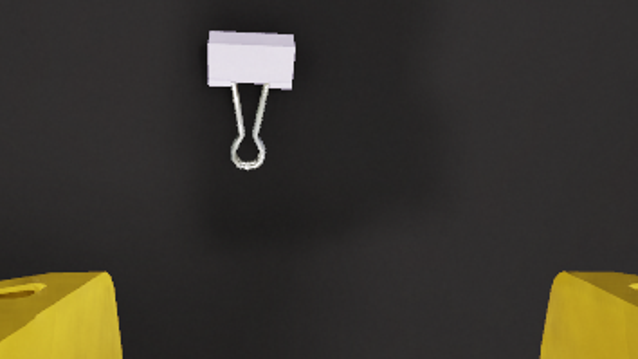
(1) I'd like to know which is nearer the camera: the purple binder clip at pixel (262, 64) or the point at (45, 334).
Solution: the point at (45, 334)
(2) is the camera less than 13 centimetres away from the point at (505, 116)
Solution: no
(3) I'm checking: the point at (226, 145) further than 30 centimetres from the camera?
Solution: no
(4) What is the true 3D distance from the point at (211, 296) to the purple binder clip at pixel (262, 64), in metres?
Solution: about 0.069 metres
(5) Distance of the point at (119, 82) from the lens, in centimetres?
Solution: about 18.4 centimetres
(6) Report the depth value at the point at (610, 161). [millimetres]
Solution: about 204 millimetres
